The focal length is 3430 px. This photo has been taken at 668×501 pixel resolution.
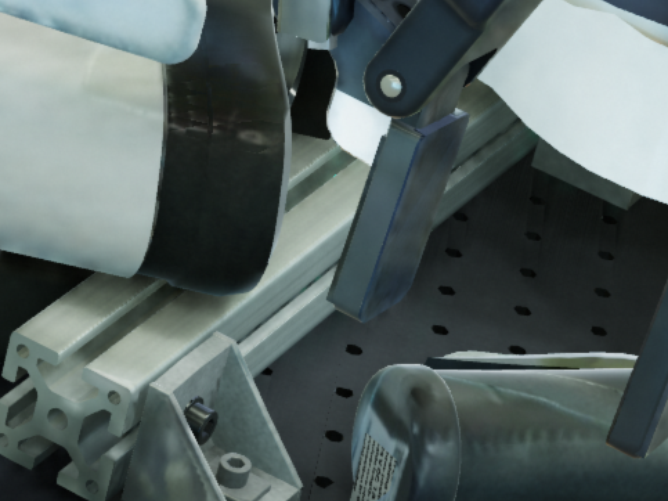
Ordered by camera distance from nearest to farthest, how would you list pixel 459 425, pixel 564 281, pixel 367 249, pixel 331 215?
1. pixel 367 249
2. pixel 459 425
3. pixel 331 215
4. pixel 564 281

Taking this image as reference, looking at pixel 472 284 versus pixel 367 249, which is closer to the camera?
pixel 367 249

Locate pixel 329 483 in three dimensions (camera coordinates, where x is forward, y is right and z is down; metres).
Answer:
(0.996, -0.001, 0.068)

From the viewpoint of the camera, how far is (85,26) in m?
0.916

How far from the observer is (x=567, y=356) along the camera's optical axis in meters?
1.001

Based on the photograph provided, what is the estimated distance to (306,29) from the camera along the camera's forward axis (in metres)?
0.586

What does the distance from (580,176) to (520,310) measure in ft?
0.298

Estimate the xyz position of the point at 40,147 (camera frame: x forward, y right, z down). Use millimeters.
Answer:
(954, -82, -29)

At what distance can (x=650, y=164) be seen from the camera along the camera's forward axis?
1.068m

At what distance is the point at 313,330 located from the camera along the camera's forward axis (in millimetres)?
1063

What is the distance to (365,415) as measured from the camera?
3.205 feet

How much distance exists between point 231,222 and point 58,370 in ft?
0.209

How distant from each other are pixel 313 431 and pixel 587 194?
0.204m

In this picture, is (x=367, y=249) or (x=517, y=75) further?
(x=517, y=75)

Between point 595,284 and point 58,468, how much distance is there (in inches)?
8.78

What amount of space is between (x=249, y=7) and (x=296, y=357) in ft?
0.440

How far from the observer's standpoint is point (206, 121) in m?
0.943

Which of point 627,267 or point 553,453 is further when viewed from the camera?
point 627,267

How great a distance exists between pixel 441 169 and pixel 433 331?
1.580 ft

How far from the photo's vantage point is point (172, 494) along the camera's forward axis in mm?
952

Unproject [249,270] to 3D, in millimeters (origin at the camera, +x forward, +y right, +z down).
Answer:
(959, -24, 6)

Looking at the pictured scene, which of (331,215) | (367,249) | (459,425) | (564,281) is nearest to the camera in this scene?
(367,249)

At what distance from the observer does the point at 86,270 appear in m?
1.011
